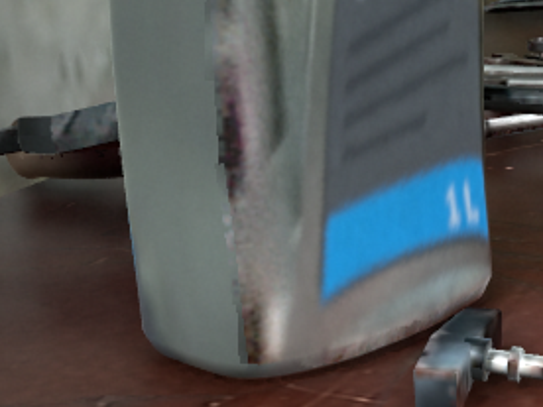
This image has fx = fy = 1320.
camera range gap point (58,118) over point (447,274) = 4.2 inches.
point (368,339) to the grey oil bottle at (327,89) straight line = 2.7 inches.
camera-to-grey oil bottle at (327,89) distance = 13.1 inches.
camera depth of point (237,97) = 12.6 inches.
